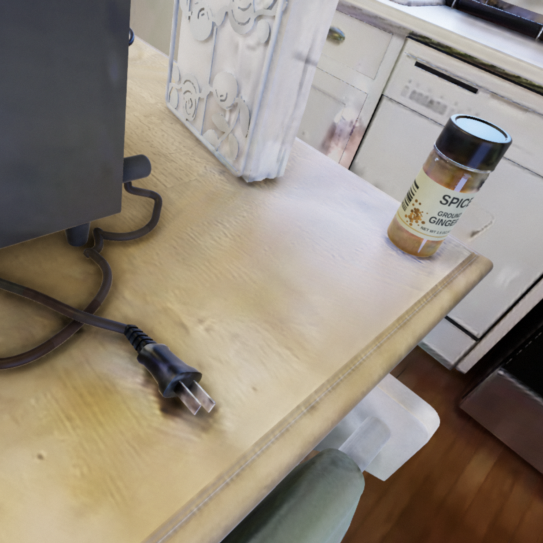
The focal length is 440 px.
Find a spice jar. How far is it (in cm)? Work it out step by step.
Location: (427, 222)
Opposite edges: (420, 168), (471, 202)
Size in the image = √((471 − 420)² + (202 − 168)²) = 61 px
Real size ≈ 4.4 cm
Depth = focal length × real size ÷ size in the image = 440 × 4.4 ÷ 61 = 31.7 cm
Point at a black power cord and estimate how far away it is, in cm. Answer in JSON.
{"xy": [161, 364], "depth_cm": 21.9}
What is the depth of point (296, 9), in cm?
29.7
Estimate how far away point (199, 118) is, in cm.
42.7
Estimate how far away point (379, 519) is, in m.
1.116
